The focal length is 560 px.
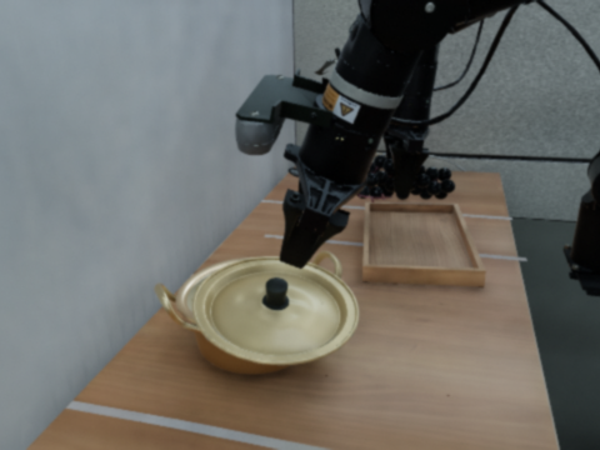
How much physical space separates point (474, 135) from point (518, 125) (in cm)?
8.6

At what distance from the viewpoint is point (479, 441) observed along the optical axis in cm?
50.2

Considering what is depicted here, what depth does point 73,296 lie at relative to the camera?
53.8cm

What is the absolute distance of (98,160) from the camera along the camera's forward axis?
0.559 meters

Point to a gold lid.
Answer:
[273, 326]

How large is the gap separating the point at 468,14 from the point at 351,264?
487 mm

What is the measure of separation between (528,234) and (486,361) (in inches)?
28.99

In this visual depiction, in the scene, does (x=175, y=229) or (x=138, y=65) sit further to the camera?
(x=175, y=229)

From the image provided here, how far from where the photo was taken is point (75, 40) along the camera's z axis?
1.673 feet

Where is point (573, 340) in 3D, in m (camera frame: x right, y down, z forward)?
(0.629, 0.267, 1.335)

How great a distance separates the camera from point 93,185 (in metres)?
0.554

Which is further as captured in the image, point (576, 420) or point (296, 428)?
point (576, 420)

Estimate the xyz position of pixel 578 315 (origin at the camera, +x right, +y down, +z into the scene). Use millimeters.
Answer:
(628, 205, 1310)

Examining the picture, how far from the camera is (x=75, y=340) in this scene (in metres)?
0.547

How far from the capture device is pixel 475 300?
0.729m

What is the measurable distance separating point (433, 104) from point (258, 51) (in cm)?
41.7

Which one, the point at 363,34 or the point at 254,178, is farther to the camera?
the point at 254,178

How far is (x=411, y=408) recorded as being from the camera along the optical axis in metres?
0.542

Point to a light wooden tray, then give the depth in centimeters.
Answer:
(439, 229), 91.9 centimeters
